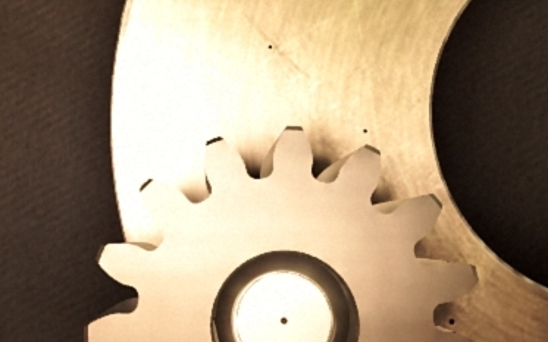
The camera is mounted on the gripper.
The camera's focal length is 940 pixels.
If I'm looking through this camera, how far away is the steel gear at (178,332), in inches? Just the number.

3.9

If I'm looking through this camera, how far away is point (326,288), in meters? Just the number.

0.100

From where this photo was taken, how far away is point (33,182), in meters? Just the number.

0.132

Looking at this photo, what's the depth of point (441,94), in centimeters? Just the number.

13.7

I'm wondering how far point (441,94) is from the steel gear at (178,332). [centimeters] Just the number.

5.8

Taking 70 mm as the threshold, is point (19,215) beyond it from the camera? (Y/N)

Y

